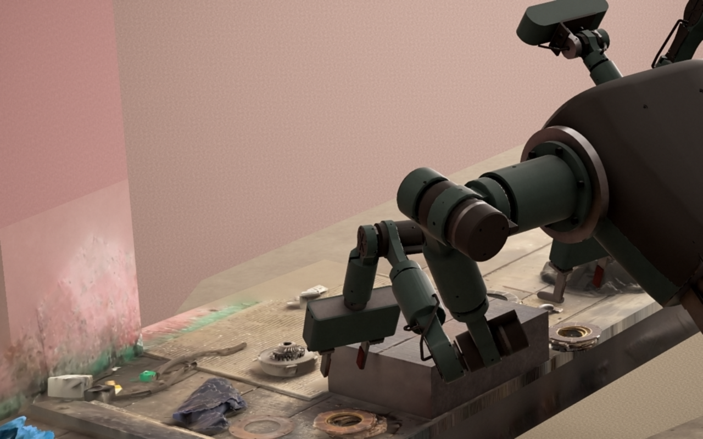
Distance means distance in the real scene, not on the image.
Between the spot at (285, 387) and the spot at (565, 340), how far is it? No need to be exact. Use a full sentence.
The distance from the spot at (565, 340) to the spot at (285, 387) is 50cm.
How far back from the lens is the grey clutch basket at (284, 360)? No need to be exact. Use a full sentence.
In camera coordinates, the grey clutch basket at (284, 360) has a depth of 408cm.
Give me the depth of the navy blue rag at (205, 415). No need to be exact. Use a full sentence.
The z-distance from the camera to the navy blue rag at (205, 415) is 387cm.
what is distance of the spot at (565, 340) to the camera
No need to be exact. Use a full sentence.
From the lens, the spot at (565, 340) is about 410cm away.
